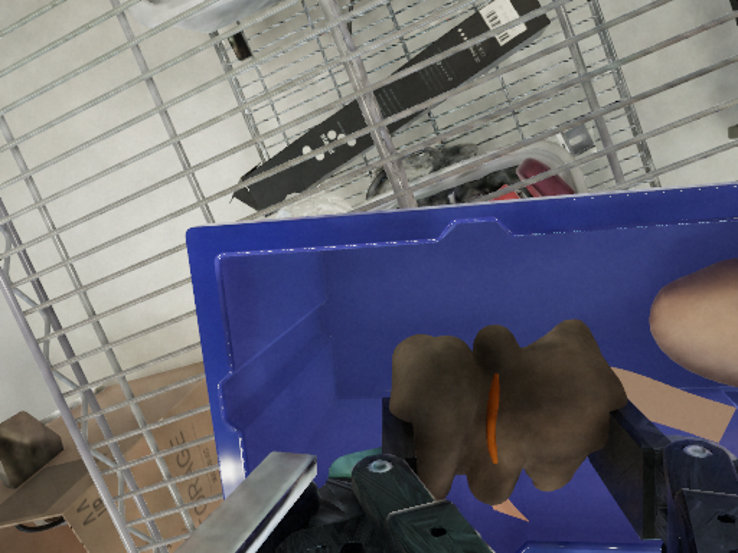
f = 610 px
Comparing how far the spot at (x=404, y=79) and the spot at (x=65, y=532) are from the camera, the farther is the spot at (x=65, y=532).
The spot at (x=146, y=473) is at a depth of 86.0 centimetres.
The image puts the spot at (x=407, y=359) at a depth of 15.4 centimetres.
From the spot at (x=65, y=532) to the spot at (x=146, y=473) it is 34.8 centimetres.
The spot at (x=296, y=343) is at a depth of 31.4 centimetres.
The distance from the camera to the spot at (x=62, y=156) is 37.5 centimetres.
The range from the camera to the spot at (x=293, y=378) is 29.3 centimetres.
